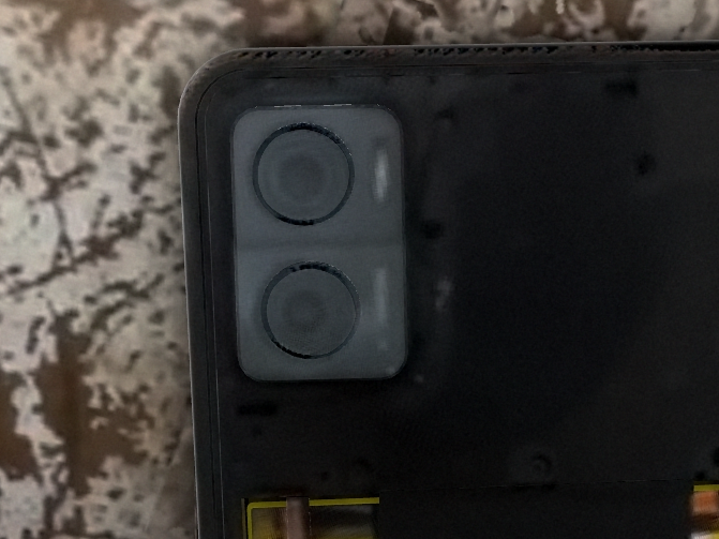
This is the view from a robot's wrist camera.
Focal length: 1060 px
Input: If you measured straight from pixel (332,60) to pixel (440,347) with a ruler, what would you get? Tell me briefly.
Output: The distance is about 3.5 cm.
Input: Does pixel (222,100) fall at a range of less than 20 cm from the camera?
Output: yep
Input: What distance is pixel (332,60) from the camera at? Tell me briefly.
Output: Pixel (332,60) sits about 11.7 cm away.
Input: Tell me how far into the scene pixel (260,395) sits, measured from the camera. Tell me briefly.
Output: Its depth is about 12.4 cm.
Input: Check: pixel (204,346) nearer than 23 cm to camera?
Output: yep
